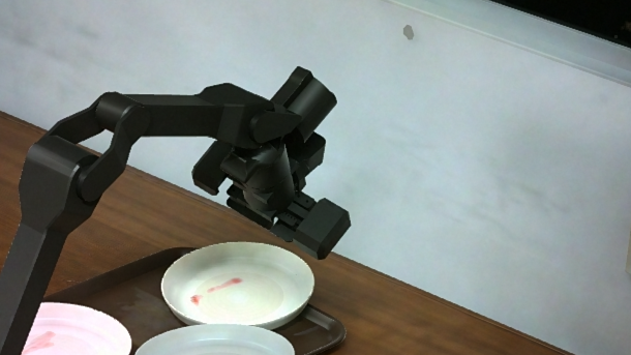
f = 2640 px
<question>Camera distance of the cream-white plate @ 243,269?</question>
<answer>3.25 m.</answer>
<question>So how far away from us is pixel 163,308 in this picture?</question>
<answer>3.18 m.</answer>
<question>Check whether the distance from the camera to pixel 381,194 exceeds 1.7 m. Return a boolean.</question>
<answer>True</answer>
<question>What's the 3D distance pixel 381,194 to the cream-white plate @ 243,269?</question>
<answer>0.19 m.</answer>
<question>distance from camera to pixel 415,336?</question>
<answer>3.17 m.</answer>
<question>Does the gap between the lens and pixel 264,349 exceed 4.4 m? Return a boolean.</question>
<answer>False</answer>
